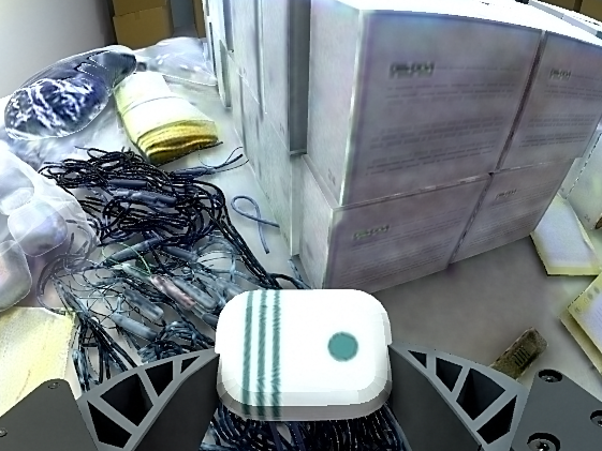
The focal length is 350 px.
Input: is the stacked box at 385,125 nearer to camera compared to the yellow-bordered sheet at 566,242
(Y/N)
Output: Y
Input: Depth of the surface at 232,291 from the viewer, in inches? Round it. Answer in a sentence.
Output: The surface at 232,291 has a depth from the camera of 9 inches.
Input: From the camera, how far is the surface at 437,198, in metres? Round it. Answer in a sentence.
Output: The surface at 437,198 sits 0.18 metres from the camera.
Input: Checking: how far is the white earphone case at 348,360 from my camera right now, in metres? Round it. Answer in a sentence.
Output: The estimated depth of the white earphone case at 348,360 from the camera is 0.10 metres.
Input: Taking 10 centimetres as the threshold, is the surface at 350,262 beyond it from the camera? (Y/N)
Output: Y
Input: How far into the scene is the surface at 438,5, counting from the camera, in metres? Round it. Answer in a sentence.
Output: The camera is separated from the surface at 438,5 by 0.12 metres.
